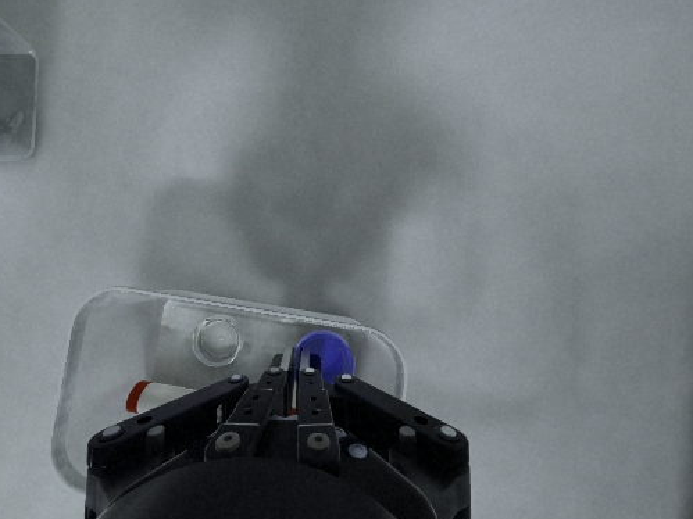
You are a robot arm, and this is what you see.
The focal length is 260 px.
Prompt: From where this photo was taken, how far away is the bottle cap at (220, 343)?
[A] 17.6 centimetres
[B] 9.0 centimetres
Response: [A] 17.6 centimetres

Prompt: Give me the range from the camera to pixel (136, 246).
[A] 4.2 centimetres
[B] 10.7 centimetres
[C] 6.7 centimetres
[D] 16.9 centimetres
Response: [D] 16.9 centimetres

Prompt: What's the distance from my viewpoint to pixel (624, 436)?
[A] 36.6 centimetres
[B] 62.5 centimetres
[C] 21.5 centimetres
Response: [C] 21.5 centimetres

Prompt: How far does the camera sit from pixel (574, 376)?
[A] 49.2 centimetres
[B] 20.9 centimetres
[C] 32.1 centimetres
Response: [B] 20.9 centimetres

Prompt: Next, the distance between pixel (574, 376) and the bottle cap at (220, 343).
[A] 16.1 centimetres
[B] 24.5 centimetres
Response: [B] 24.5 centimetres

Prompt: Less than 40 centimetres from the camera: is that where pixel (227, 344) is?
[A] No
[B] Yes
Response: [B] Yes

